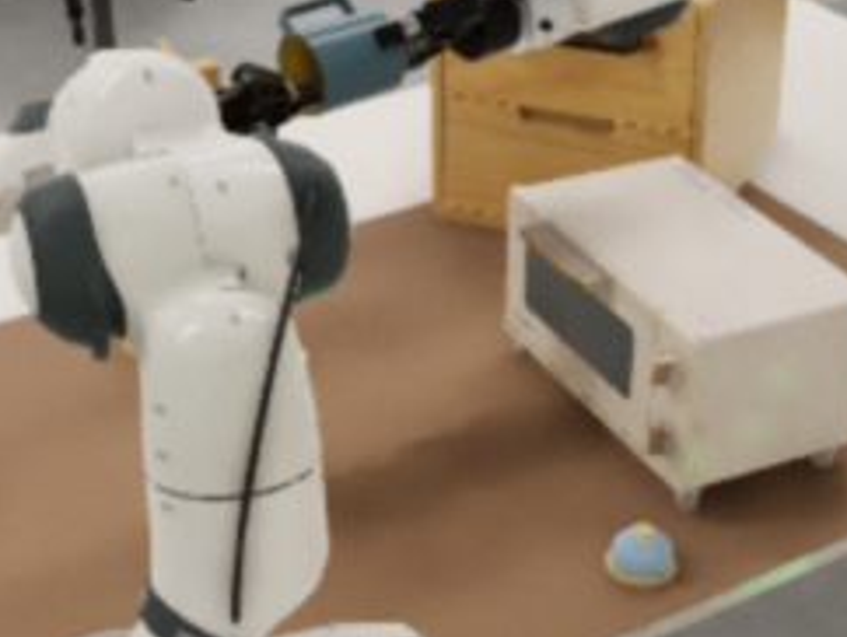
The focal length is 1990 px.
1. How wide should I open the fingers to get around the white toaster oven (metres)?
0.27 m
2. I'd like the real length of the white toaster oven, please. Give it in metres.
0.41 m
